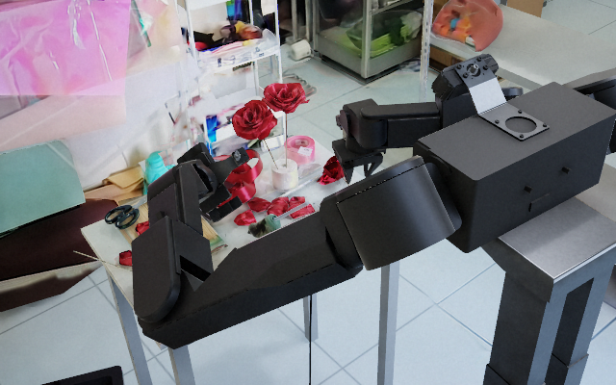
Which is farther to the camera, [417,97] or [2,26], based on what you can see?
[417,97]

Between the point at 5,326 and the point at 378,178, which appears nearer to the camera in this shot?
the point at 378,178

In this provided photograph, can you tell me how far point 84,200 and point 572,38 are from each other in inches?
68.24

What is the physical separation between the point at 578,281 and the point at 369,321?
1.39 meters

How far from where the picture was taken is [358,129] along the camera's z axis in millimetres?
1413

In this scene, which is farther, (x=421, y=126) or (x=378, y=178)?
(x=421, y=126)

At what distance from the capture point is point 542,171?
3.003 ft

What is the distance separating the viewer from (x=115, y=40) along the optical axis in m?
2.14

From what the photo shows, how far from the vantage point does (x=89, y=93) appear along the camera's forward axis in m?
2.17

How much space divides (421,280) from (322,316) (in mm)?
362

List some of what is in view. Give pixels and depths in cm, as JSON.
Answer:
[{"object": "mint green sheet", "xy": [47, 192], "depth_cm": 235.2}, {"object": "white spool", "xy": [287, 179], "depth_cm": 160.5}, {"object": "red rose", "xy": [290, 92], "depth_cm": 151.0}, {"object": "green hot glue gun", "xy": [254, 229], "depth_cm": 145.8}]

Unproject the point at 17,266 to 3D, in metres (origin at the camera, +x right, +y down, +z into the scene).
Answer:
(-0.962, 0.244, 2.377)

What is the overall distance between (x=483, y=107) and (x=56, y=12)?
1467 millimetres

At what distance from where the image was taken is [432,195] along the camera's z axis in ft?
2.79

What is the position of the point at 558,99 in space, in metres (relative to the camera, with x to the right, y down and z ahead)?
(0.343, -0.127, 0.981)

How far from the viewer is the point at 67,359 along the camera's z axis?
2.18 metres

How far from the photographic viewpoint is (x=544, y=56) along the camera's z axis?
7.521 feet

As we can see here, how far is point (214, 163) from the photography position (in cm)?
135.6
